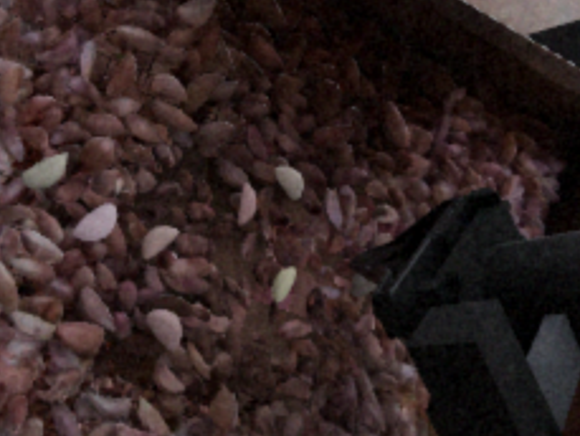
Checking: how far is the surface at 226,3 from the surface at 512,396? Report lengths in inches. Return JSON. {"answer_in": 10.4}
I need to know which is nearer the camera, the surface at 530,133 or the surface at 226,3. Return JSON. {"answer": "surface at 226,3"}
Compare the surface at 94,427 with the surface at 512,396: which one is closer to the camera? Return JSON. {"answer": "surface at 512,396"}
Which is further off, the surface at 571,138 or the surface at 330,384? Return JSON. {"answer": "surface at 571,138"}
